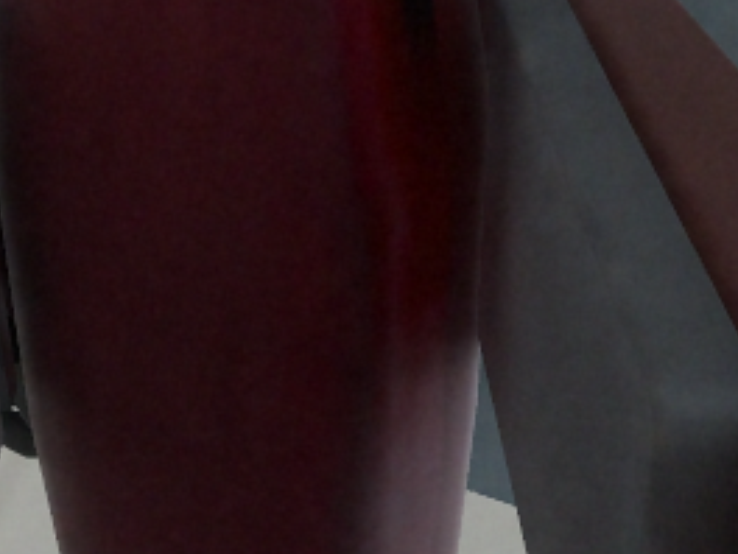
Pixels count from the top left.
What is the depth value of the red screwdriver at <278, 353> in inches?

2.4

So how far away from us is point <675, 166> in this picture in inches?

1.8

Say the depth of point <283, 188>. (in inches)

2.2

Looking at this photo, what's the depth of point <141, 208> in inches?

2.2

Looking at this photo, what's the depth of point <264, 146> in inches?

2.2

Point <292, 409> and point <141, 208>: distance in inches?

0.5

Taking 1 inch as the threshold, is point <392, 474> beyond it from the camera? Answer yes or no.

yes

